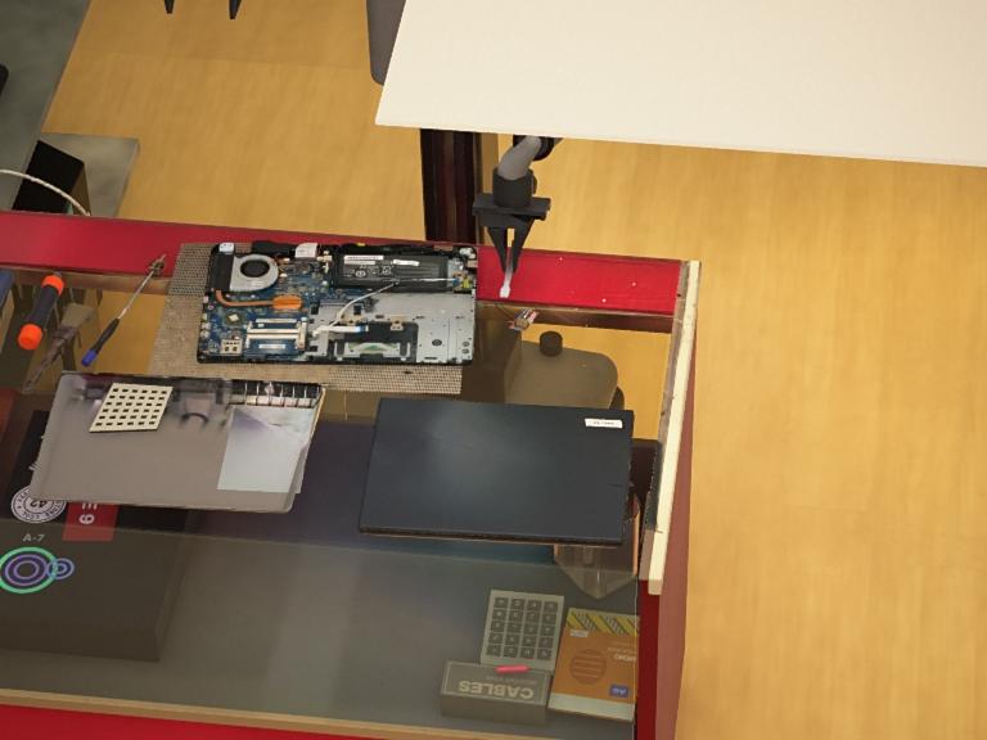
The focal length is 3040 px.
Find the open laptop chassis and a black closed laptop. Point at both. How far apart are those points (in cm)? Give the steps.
Open laptop chassis: at (260, 329), depth: about 424.8 cm
Black closed laptop: at (444, 451), depth: about 404.3 cm
Offset in the image plane: about 30.8 cm
Depth offset = 424.8 - 404.3 = 20.5 cm
Straight-line distance = sqrt(offset in the image plane^2 + depth offset^2) = sqrt(30.8^2 + 20.5^2) = 37.0 cm
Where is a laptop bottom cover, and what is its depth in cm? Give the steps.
Location: (165, 437)
Opposite edges: (43, 435), (308, 448)
Apparent size = sqrt((308 - 43)^2 + (448 - 435)^2) = 265 px
True size: about 36.0 cm
Depth = focal length * true size / apparent size = 3040 * 36.0 / 265 = 413.0 cm
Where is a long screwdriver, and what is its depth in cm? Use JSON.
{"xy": [89, 359], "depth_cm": 421.6}
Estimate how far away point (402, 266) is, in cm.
433.4
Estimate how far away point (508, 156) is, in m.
4.16
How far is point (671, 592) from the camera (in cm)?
429.5
